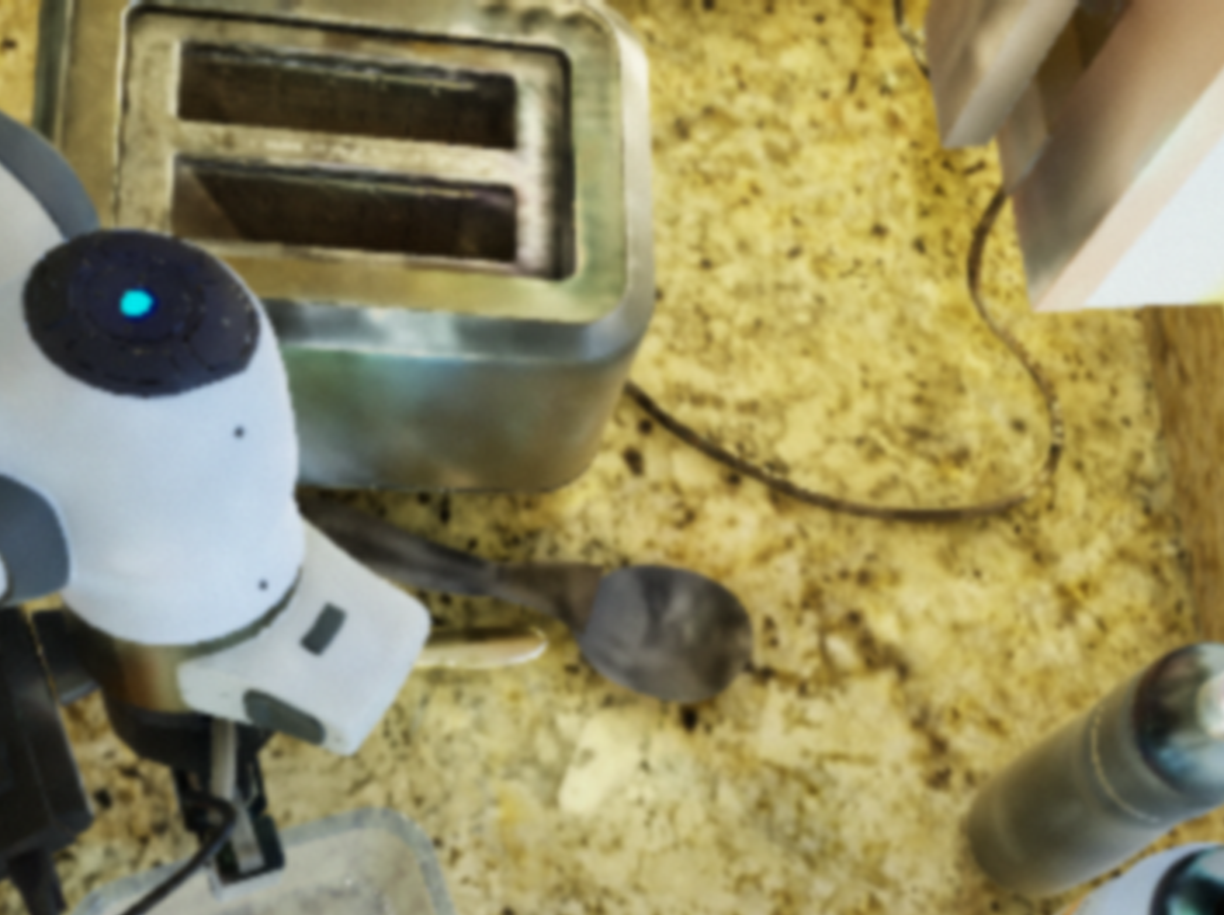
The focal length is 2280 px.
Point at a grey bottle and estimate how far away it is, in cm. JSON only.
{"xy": [1045, 830], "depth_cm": 106.5}
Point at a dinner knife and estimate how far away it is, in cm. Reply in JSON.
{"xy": [501, 649], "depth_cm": 112.1}
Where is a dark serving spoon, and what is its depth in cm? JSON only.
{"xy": [698, 632], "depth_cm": 114.9}
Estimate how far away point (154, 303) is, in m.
0.711
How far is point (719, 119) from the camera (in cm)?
125.0
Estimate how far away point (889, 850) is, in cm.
115.0
